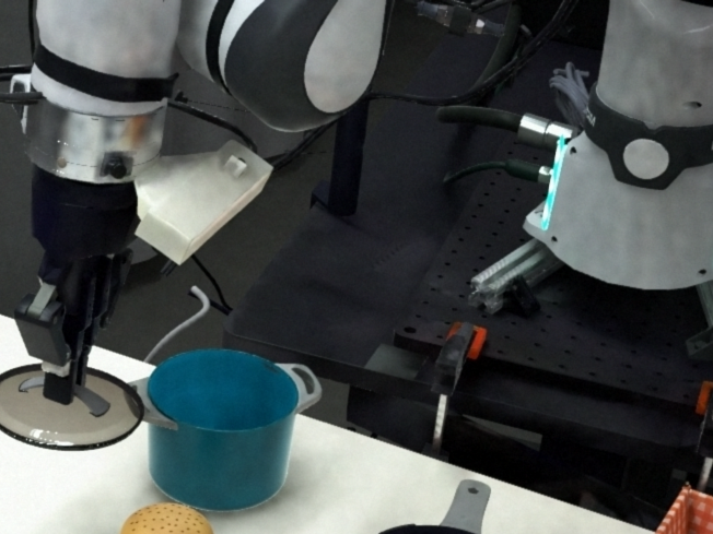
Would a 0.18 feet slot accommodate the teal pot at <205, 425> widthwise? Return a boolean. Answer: False
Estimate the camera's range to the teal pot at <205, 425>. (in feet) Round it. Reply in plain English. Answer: The depth is 5 feet.
